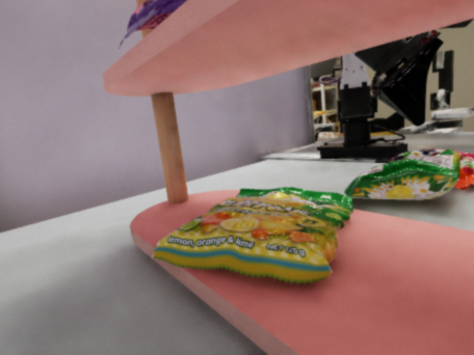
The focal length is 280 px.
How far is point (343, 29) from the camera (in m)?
0.17
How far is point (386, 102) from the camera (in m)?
0.46
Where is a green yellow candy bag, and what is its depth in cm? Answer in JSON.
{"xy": [396, 186], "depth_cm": 35.8}
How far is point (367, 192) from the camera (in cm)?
37.4
